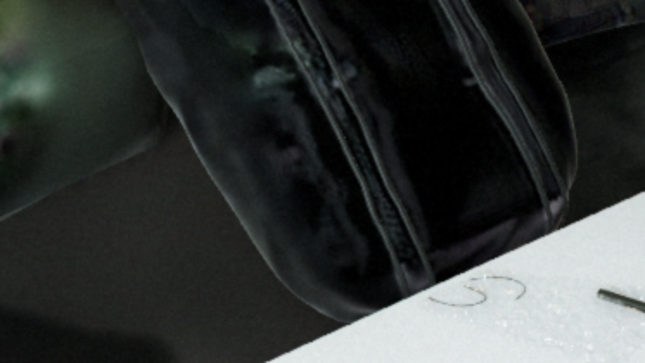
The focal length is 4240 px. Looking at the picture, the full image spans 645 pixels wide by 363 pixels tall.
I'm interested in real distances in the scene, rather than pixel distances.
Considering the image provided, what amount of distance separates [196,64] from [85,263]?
0.931 ft

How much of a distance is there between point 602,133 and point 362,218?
1.330ft

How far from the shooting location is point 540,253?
13.313 ft

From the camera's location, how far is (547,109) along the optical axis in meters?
4.195

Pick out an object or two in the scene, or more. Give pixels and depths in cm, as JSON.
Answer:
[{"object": "clear plastic bag", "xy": [609, 318], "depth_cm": 399.8}]

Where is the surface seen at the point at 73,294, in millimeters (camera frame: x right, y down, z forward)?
(-253, 115, 4301)

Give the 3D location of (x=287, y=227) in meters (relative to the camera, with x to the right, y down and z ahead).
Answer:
(-0.034, 0.045, 4.139)

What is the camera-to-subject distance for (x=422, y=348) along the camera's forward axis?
13.095 feet

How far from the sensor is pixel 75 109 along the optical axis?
4248 millimetres

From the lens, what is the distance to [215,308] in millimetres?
4287

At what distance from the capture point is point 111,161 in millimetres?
4354

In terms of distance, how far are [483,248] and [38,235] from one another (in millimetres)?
488

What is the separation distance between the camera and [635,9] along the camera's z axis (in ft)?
14.585

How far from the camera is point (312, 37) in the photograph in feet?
13.433

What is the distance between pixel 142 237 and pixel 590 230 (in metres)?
0.518
